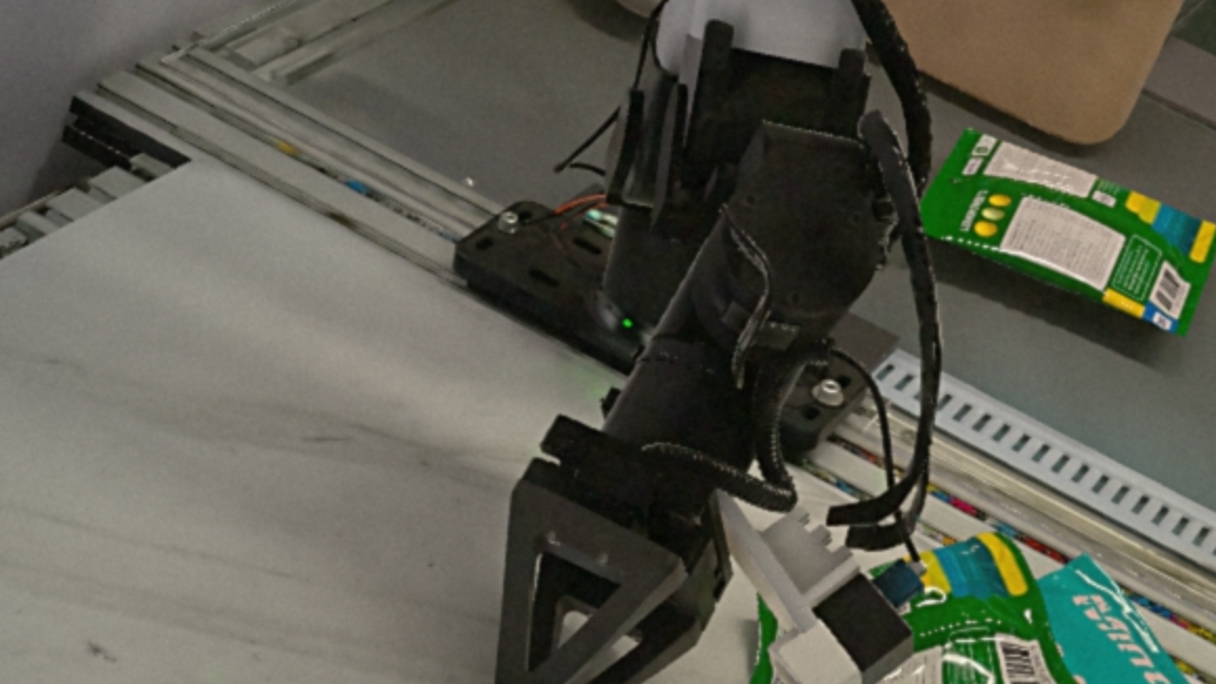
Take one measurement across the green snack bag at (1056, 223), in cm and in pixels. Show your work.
Actual span ≈ 15.6 cm
Edge pixels: (937, 176), (1204, 283)
Apparent span = √((1204 - 937)² + (283 - 176)²) = 288 px
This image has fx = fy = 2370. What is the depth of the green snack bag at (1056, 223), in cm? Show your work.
Distance = focal length × actual span / apparent span = 2370 × 15.6 / 288 = 128.4 cm
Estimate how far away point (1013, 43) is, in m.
1.37
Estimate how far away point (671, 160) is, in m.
0.91
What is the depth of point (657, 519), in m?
0.89
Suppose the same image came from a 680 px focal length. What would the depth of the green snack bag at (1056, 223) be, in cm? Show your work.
Distance = focal length × actual span / apparent span = 680 × 15.6 / 288 = 36.8 cm
